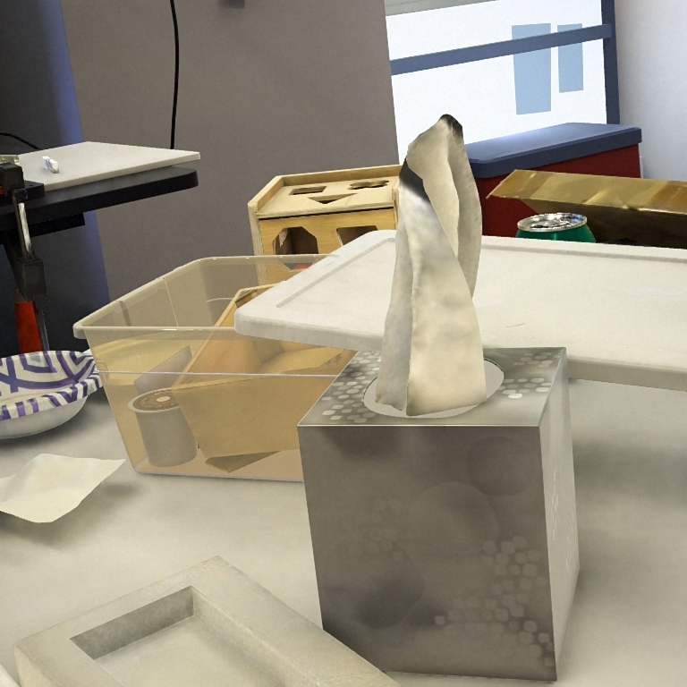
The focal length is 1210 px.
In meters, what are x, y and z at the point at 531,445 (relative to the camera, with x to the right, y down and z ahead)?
(0.082, 0.045, 0.527)

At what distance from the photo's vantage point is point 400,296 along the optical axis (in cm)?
57.8

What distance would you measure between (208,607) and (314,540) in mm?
86

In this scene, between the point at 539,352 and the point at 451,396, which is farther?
the point at 539,352

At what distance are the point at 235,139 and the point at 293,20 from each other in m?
0.27

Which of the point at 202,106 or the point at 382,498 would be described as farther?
the point at 202,106

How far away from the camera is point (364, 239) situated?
0.90 metres

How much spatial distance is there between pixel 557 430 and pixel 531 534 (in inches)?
2.47

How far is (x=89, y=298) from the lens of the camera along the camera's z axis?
2.38m

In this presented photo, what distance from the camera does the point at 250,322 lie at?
760 mm

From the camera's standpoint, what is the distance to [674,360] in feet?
2.09

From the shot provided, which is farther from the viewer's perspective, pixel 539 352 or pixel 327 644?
pixel 539 352

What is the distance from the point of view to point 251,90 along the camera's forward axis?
236.9cm

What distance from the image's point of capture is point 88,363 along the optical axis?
102.6cm

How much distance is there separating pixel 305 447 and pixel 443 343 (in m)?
0.08

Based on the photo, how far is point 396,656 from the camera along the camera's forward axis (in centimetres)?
58.1

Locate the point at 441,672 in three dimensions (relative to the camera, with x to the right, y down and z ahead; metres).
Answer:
(0.047, 0.157, 0.576)

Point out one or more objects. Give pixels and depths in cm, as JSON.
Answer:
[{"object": "white napkin", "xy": [43, 476], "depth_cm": 82.2}, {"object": "gray tissue box", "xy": [410, 504], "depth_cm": 55.3}]
